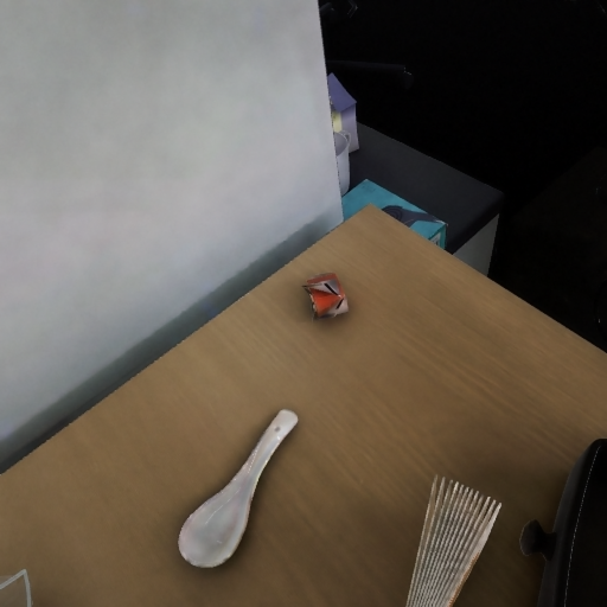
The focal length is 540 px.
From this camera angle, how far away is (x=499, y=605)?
0.360m

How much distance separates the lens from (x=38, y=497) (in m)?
0.461

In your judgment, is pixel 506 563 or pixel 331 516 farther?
pixel 331 516

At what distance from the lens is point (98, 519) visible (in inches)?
17.33

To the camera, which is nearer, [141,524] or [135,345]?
[141,524]

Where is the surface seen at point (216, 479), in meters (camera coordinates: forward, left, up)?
(0.444, 0.071, -0.144)

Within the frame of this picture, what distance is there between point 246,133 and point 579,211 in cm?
130.6

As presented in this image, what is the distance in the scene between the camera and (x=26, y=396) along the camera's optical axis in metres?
0.550

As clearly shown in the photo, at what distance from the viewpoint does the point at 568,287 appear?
1.386 metres

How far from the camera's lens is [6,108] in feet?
1.254

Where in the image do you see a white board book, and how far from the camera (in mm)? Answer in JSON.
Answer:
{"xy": [448, 562], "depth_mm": 290}

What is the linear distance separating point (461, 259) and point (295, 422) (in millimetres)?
494

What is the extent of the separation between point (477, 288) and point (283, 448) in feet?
0.772

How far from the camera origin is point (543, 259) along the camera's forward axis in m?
1.452

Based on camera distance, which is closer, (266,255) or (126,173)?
(126,173)

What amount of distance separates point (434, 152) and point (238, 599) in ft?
5.366

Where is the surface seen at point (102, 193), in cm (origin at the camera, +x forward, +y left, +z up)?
(46.9, 17.4, 9.5)

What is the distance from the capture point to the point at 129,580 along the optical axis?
40.8cm

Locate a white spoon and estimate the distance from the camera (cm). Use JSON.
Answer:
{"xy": [225, 518], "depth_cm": 42.1}
